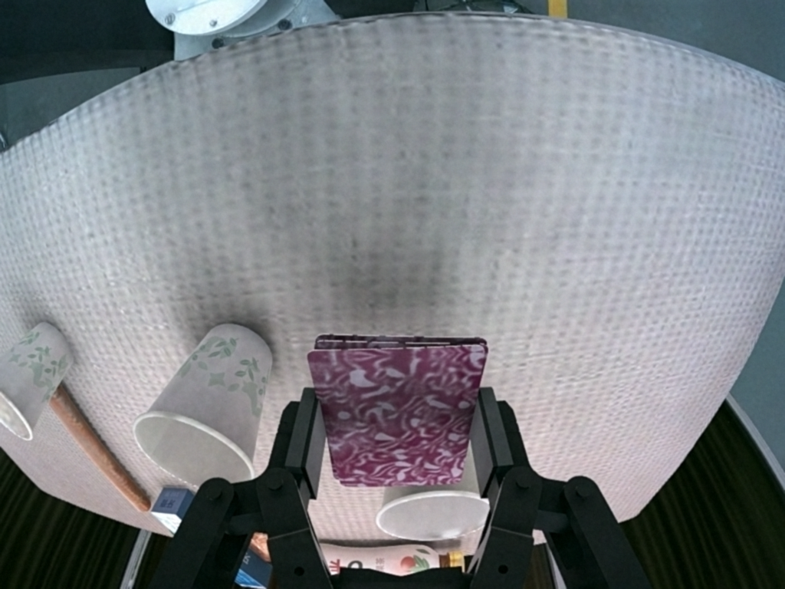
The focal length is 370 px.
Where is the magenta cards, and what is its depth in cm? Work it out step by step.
Position in the image: (398, 438)
Opposite edges: (322, 419), (473, 414)
Apparent size = √((473 - 322)² + (419 - 414)²) = 151 px
Real size ≈ 5.6 cm
Depth = focal length · real size / apparent size = 370 · 5.6 / 151 = 13.7 cm
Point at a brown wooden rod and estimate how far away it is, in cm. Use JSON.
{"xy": [73, 421], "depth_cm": 27.8}
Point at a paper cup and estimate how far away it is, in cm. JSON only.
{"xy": [39, 356], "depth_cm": 20.5}
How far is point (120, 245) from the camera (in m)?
0.196
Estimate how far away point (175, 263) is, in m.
0.203
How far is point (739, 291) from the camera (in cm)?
21.2
